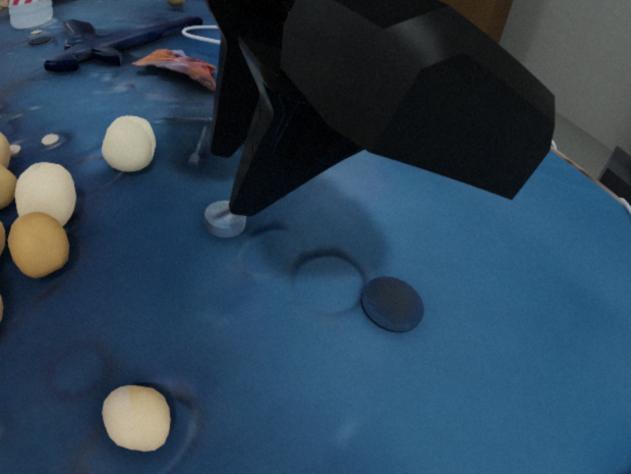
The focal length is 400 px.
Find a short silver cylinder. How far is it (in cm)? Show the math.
Position in the image: (217, 224)
Opposite edges: (204, 219), (246, 219)
Apparent size = 246 - 204 = 42 px
Physical size: about 2.0 cm
Distance from the camera = focal length * physical size / apparent size = 400 * 2.0 / 42 = 19.0 cm
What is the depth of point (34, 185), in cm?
16.0
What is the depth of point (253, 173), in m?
0.140
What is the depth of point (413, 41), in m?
0.053
